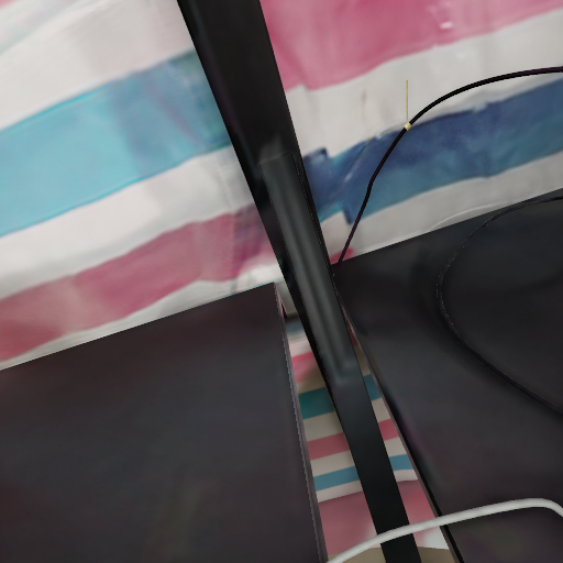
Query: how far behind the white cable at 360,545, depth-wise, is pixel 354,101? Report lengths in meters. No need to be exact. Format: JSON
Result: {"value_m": 0.13}
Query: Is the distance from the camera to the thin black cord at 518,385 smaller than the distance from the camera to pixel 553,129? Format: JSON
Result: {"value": true}
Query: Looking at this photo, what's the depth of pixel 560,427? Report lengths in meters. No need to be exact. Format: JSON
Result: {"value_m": 0.18}
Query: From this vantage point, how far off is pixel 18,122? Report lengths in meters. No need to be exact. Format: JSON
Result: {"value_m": 0.24}
